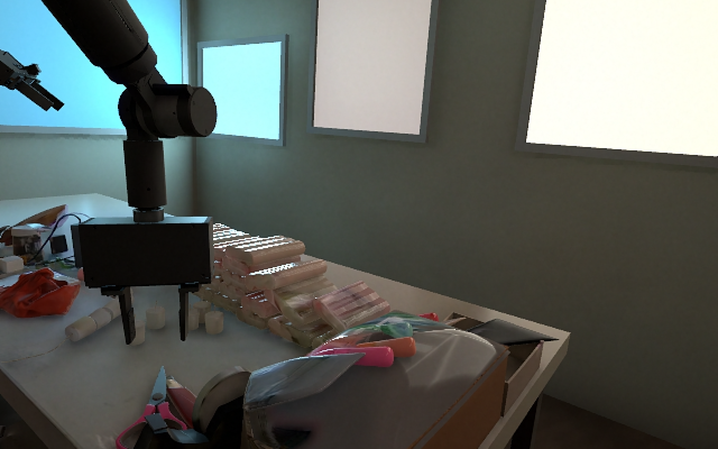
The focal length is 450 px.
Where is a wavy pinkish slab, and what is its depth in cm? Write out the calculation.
Location: (288, 272)
Endpoints: (245, 285), (326, 265)
Apparent size = √((326 − 245)² + (285 − 265)²) = 83 px
Real size ≈ 18.6 cm
Depth = focal length × real size ÷ apparent size = 450 × 18.6 ÷ 83 = 100.8 cm
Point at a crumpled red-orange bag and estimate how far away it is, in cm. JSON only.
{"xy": [51, 294], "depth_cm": 97.3}
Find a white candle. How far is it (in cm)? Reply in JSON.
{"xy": [89, 326], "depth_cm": 88.9}
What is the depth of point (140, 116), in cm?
53.2
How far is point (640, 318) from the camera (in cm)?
183.6
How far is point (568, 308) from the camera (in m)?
2.00
